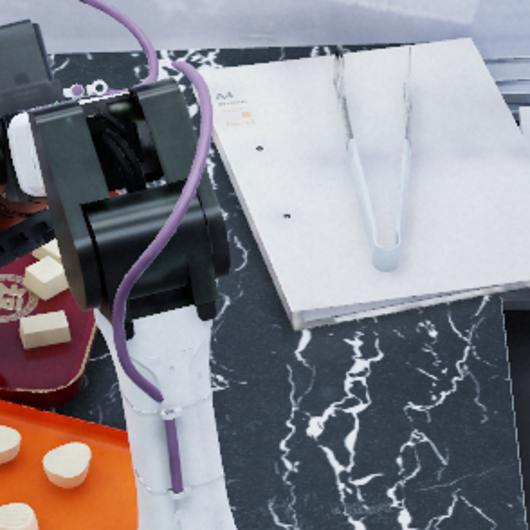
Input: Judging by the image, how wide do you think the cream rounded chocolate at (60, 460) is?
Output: The real-world width of the cream rounded chocolate at (60, 460) is close to 3 cm.
